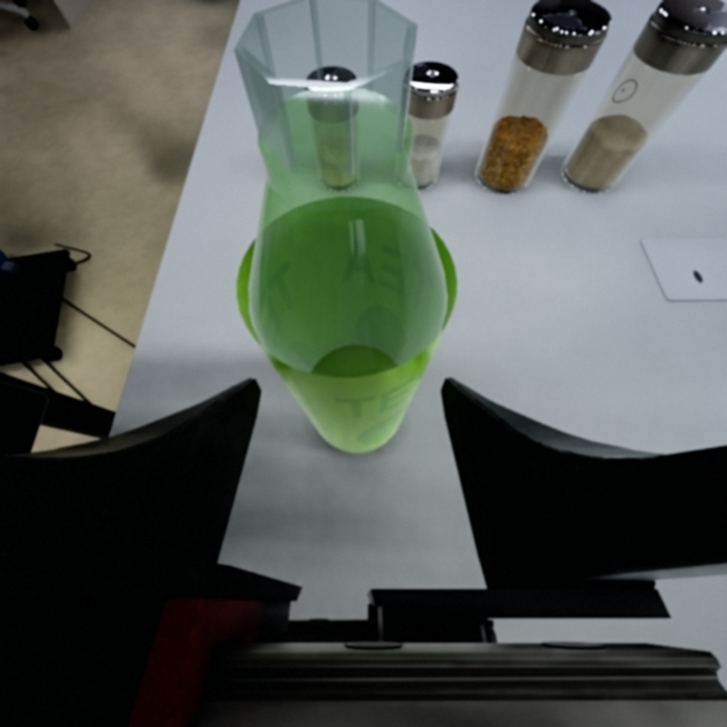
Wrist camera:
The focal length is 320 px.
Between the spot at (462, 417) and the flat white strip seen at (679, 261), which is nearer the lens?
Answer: the spot at (462, 417)
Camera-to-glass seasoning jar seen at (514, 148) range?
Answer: 28.1 centimeters
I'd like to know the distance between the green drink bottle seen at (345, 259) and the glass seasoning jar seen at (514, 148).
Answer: 30.8 centimeters
